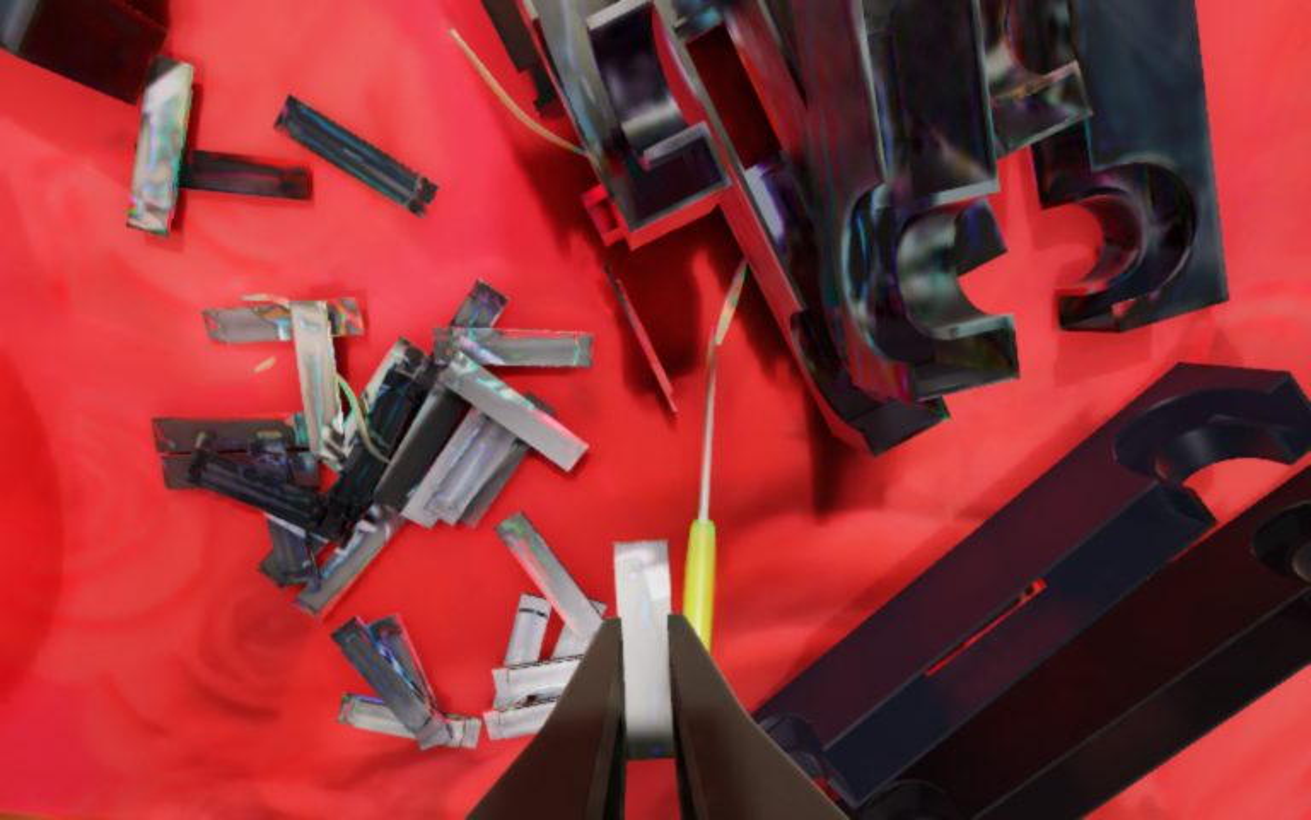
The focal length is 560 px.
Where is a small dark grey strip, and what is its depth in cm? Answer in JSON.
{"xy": [304, 564], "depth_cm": 16.3}
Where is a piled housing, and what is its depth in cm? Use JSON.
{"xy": [893, 146], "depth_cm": 12.6}
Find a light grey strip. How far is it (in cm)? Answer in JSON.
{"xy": [530, 673], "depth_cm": 17.2}
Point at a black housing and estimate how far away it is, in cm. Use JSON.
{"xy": [850, 701], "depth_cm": 15.7}
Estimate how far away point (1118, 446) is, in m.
0.17
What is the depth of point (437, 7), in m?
0.14
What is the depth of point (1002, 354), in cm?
10.9
